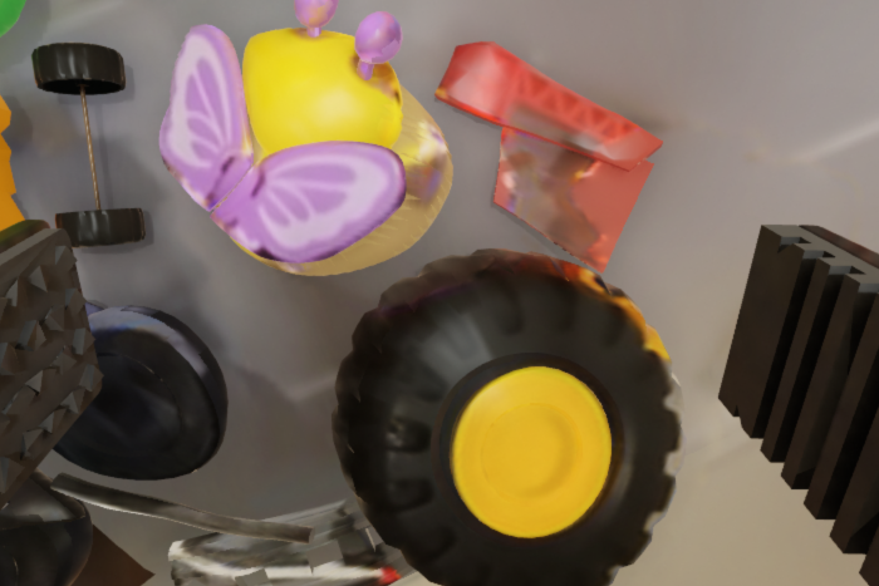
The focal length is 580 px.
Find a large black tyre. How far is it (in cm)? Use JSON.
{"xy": [573, 447], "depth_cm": 13.1}
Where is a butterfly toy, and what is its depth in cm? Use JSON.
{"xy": [281, 141], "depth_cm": 11.9}
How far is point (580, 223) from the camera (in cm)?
15.7
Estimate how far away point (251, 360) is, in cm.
15.6
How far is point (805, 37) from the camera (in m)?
0.17
